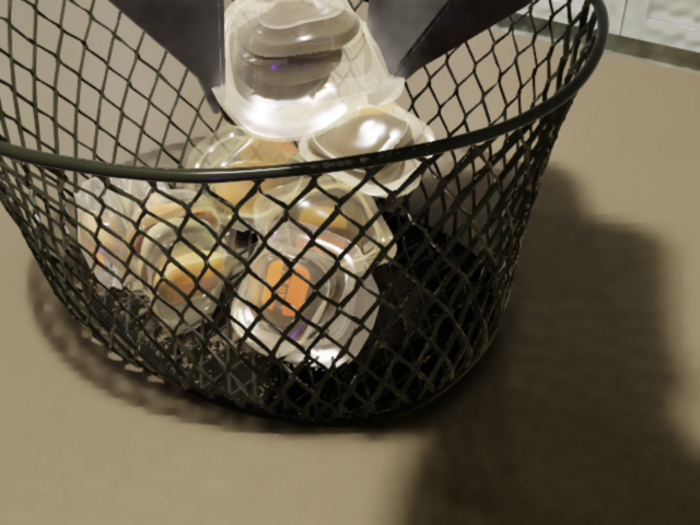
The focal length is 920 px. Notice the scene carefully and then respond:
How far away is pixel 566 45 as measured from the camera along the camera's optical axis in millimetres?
280

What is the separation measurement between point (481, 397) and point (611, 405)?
0.133 feet

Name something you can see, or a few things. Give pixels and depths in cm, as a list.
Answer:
- black wire mesh basket (311, 415): 27.7 cm

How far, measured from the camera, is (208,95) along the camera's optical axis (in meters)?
0.227

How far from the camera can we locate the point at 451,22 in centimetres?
19.9

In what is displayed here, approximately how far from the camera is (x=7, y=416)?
282 mm

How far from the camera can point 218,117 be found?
432 mm

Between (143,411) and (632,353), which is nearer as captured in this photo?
(143,411)

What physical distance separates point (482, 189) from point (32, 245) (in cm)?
18.9

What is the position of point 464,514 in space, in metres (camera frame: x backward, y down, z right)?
(-0.254, 0.070, 0.032)

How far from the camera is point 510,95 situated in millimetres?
452

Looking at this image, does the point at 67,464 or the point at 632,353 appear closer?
the point at 67,464

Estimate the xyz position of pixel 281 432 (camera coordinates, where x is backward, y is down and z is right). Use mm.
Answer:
(-277, 51, -21)

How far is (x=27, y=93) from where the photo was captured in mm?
450

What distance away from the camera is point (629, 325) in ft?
1.040

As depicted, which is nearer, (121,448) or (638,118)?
(121,448)

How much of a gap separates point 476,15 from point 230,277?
0.167 m

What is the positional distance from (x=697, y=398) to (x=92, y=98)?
1.010ft
